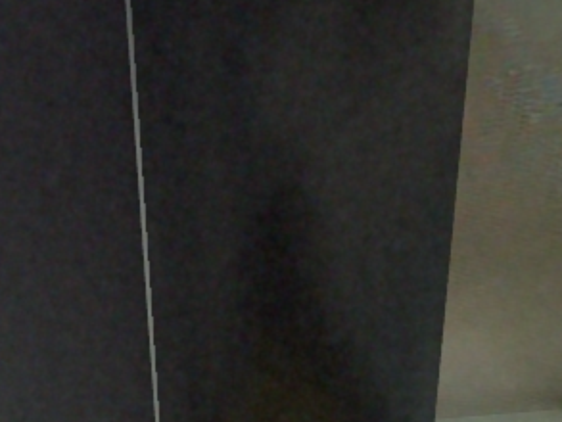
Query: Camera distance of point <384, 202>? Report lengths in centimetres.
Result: 4.4 cm
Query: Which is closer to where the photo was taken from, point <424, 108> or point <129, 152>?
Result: point <424, 108>
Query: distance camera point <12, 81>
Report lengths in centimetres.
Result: 9.2 cm
